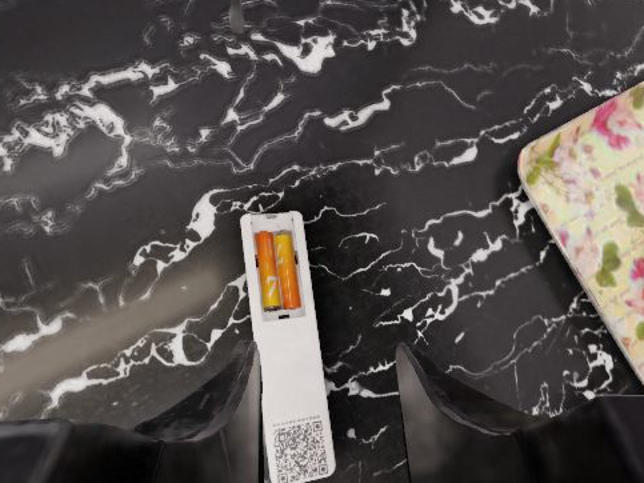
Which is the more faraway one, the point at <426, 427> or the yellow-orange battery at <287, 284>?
the yellow-orange battery at <287, 284>
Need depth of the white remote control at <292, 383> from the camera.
19.7 cm
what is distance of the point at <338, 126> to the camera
27.2 cm
